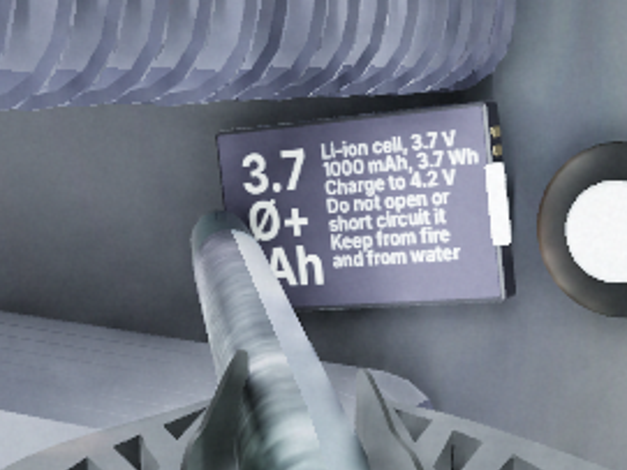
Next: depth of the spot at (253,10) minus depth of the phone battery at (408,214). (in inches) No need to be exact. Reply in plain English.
Estimated -3 in.

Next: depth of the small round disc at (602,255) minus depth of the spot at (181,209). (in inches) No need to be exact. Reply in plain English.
Estimated -2 in.

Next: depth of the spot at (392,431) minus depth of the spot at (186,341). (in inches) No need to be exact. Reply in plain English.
Estimated -7 in.

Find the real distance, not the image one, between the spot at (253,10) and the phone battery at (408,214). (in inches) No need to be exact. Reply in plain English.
Straight line: 3 in.

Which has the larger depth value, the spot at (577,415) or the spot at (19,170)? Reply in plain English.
The spot at (19,170) is further away.

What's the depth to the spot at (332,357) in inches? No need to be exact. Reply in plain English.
Maybe 12 in.

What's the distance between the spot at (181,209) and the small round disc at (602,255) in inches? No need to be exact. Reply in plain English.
approx 3 in

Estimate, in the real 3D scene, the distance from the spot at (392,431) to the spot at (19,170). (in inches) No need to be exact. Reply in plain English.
I'd say 8 in.

